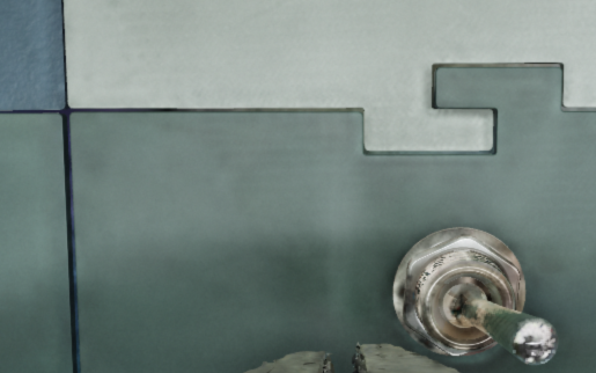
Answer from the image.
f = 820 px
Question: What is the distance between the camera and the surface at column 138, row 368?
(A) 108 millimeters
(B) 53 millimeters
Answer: (A) 108 millimeters

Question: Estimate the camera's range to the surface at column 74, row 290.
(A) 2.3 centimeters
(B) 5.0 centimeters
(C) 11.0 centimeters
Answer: (C) 11.0 centimeters

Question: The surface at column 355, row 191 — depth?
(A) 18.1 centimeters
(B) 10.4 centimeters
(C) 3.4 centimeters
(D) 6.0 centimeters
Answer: (B) 10.4 centimeters

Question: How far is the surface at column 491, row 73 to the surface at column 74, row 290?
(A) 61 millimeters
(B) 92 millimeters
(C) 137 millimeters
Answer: (A) 61 millimeters

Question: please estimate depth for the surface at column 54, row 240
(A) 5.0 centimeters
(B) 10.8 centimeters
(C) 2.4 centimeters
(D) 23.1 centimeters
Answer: (B) 10.8 centimeters

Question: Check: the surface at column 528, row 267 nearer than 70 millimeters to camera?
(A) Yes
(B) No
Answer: (B) No

